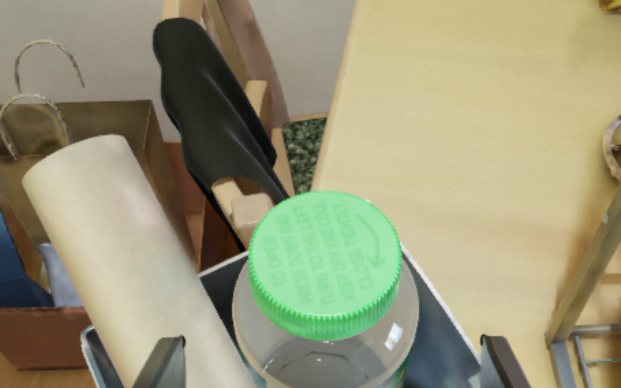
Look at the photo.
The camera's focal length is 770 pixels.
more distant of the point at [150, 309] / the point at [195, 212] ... point at [195, 212]
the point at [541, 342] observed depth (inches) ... 28
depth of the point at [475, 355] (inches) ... 13
